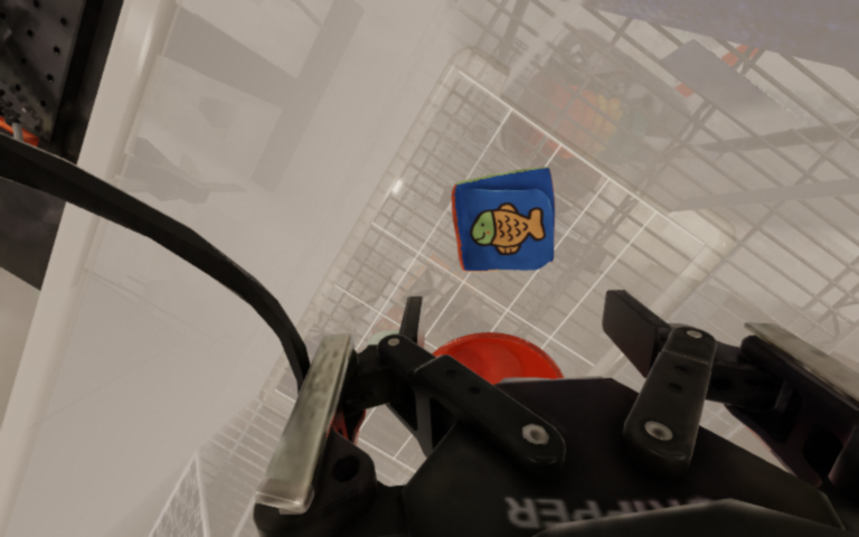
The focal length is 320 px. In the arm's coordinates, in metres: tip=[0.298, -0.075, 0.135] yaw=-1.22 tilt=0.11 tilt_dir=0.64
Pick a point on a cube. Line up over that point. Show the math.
Cube: at (500, 229)
Going straight down, the gripper lands at: (491, 262)
Error right in the image ≈ 0.008 m
Error up in the image ≈ 0.024 m
Image right, in the arm's axes = (cos(yaw), sin(yaw)) = (cos(-1.22), sin(-1.22)) = (0.344, -0.939)
Image up, in the arm's axes = (-sin(yaw), cos(yaw)) = (0.939, 0.344)
Move = error right × image right + error up × image up = 0.008 × (0.344, -0.939) + 0.024 × (0.939, 0.344) = (0.025, 0.001) m
Goal = tip + move = (0.298, -0.075) + (0.025, 0.001) = (0.323, -0.074) m
Distance to move = √(0.025² + 0.001²) = 0.025 m
Lined up before moving (within 0.02 m)? 0.025 ≥ 0.02, so no
